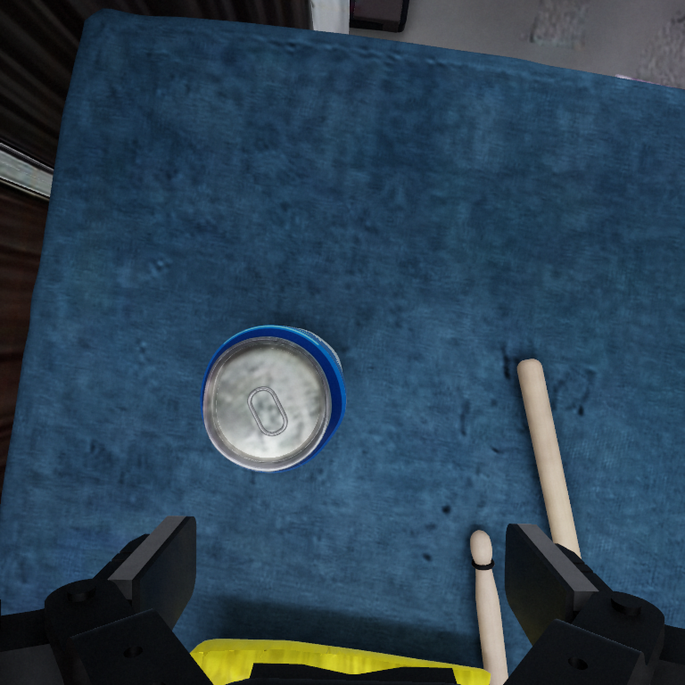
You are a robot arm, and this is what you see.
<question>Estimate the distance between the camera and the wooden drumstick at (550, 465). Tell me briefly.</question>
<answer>It's 0.305 m away.</answer>
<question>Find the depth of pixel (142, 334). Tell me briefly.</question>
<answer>It's 0.322 m away.</answer>
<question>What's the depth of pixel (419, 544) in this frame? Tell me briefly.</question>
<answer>Approximately 0.322 m.</answer>
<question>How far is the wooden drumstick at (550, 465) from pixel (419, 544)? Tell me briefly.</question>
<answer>About 0.097 m.</answer>
